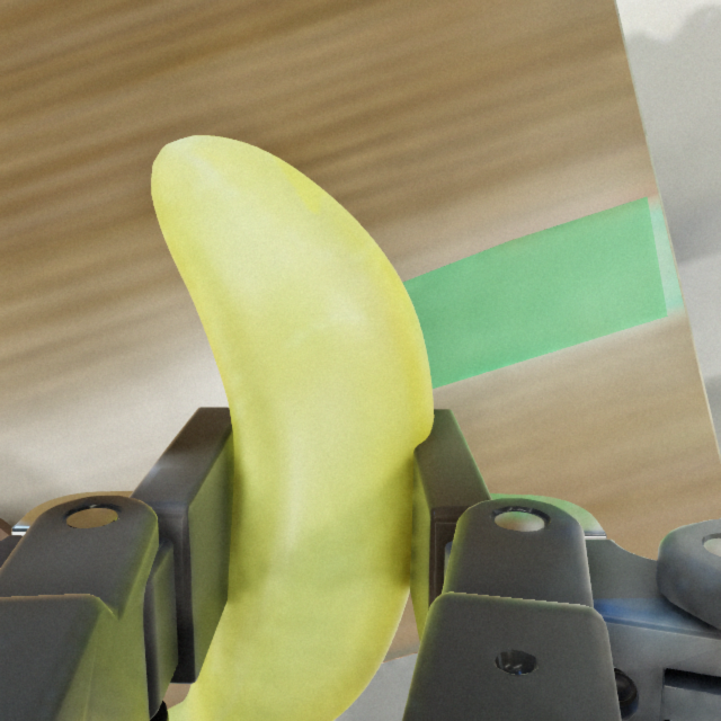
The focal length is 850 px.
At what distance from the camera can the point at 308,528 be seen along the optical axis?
10.3 cm

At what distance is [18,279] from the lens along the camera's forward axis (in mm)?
163

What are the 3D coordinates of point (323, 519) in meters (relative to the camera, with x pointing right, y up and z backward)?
(-0.004, -0.019, -0.103)

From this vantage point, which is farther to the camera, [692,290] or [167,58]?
[692,290]

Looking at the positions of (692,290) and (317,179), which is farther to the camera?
(692,290)

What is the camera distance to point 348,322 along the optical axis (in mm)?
100

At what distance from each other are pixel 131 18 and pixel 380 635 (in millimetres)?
113

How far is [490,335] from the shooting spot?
0.550ft

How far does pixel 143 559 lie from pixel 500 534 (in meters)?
0.032

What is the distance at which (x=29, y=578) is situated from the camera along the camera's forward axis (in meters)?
0.069

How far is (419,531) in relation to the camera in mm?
99

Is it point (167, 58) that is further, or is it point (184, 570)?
point (167, 58)

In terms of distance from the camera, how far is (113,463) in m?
0.174

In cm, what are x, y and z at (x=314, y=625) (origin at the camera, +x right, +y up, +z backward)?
(-0.6, -3.4, -10.8)

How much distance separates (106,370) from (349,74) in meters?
0.074

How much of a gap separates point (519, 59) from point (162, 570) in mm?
114

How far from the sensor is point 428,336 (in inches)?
6.59
